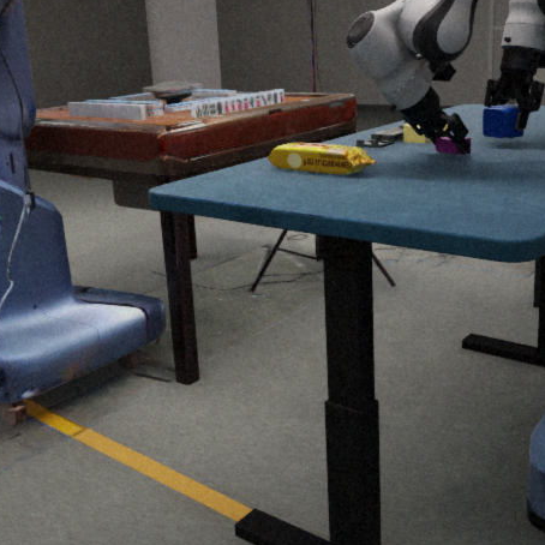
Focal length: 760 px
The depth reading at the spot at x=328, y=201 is 120 centimeters.
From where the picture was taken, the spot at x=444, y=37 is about 125 centimeters away.
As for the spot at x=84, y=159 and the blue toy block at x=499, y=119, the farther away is the spot at x=84, y=159.
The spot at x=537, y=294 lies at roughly 273 centimeters from the camera.
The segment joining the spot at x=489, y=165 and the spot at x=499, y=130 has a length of 19 centimeters.
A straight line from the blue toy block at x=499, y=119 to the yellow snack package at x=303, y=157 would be 44 centimeters long.
